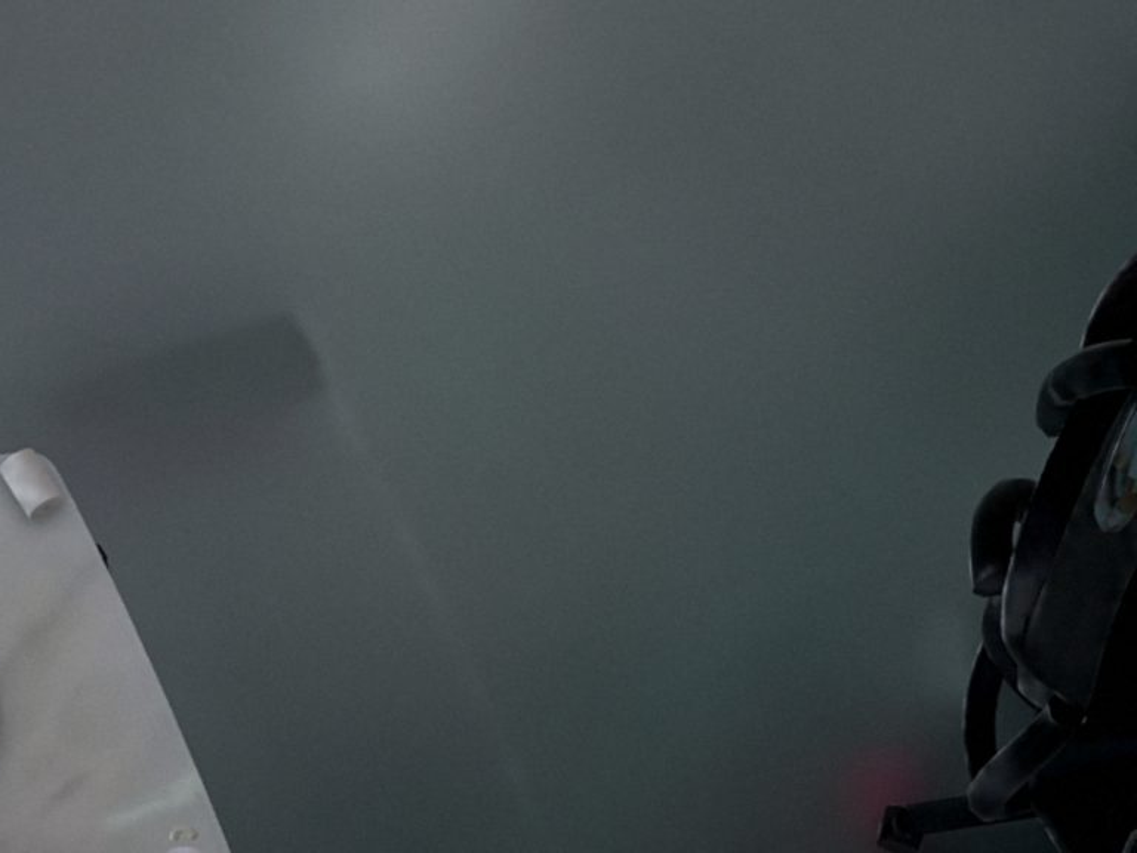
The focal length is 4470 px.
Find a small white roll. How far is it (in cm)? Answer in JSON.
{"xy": [39, 486], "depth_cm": 453.8}
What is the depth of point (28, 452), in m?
4.555
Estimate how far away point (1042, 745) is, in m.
4.636
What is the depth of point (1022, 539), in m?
4.308
